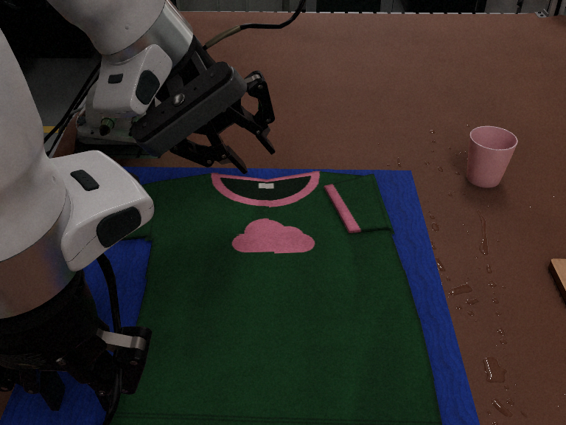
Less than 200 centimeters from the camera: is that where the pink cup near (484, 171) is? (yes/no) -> Yes
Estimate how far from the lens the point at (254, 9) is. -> 241.1 centimeters
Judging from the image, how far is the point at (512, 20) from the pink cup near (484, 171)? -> 84.6 centimeters
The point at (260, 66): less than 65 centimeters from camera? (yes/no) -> No
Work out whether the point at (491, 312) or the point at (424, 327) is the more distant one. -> The point at (491, 312)
